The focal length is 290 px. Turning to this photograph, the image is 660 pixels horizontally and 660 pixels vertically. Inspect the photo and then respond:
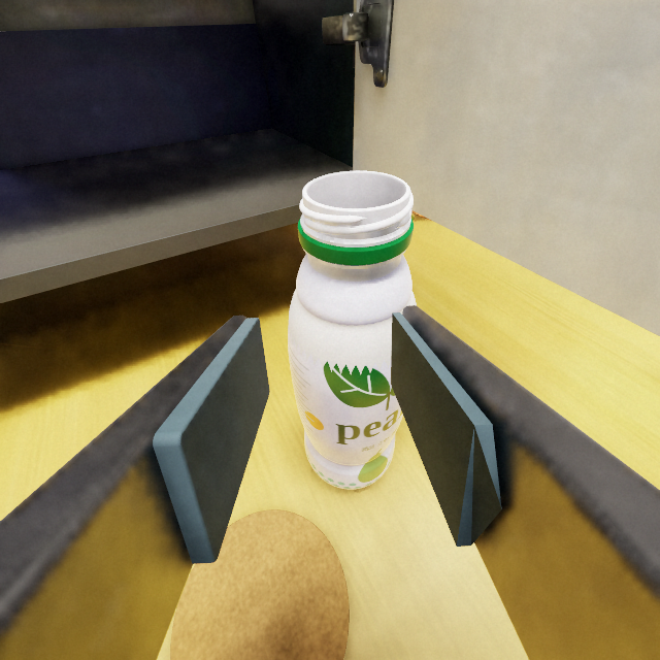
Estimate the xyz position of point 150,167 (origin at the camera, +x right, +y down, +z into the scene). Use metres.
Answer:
(-0.214, -0.193, 0.348)

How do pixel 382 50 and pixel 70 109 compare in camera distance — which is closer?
pixel 382 50

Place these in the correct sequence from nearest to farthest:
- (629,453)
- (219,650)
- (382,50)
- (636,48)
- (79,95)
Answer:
(636,48), (219,650), (382,50), (629,453), (79,95)

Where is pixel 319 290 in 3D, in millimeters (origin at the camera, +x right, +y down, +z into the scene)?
(-4, -14, 104)

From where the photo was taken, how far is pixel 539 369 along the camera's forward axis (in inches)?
11.20

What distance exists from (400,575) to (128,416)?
21.4cm

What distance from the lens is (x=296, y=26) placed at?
31.8 centimetres

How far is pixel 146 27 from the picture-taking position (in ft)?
1.144

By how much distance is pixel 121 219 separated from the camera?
0.247 meters

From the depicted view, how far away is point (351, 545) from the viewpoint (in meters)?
0.192

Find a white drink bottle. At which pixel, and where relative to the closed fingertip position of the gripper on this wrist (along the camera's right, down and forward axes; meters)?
(358, 421), offset (0.014, 0.037, 0.062)

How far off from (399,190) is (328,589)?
21.7 cm

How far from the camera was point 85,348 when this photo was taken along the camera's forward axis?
1.070ft

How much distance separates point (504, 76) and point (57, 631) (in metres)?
0.219

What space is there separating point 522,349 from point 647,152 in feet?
0.732

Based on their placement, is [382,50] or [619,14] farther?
[382,50]

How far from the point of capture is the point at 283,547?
0.190 m

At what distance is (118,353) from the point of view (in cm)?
31.9
